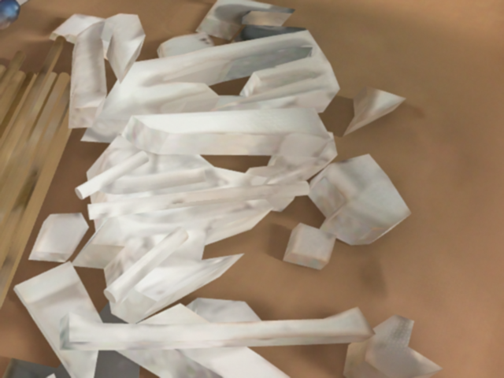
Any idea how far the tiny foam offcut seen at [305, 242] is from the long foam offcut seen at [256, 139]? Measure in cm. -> approx. 4 centimeters
